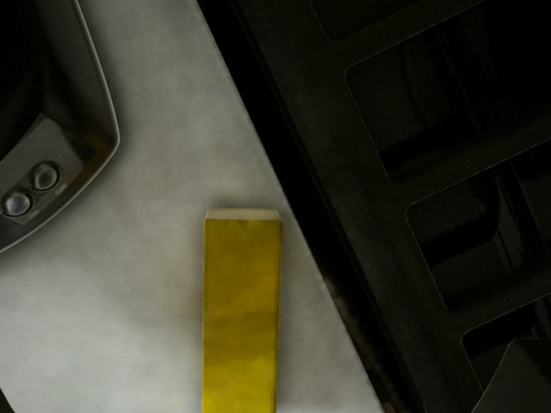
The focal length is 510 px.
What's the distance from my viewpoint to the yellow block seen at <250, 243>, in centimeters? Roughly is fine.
18 cm
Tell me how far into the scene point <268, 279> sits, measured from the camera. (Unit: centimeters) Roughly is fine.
18 cm
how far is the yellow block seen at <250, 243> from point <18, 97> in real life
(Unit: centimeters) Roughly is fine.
9 cm
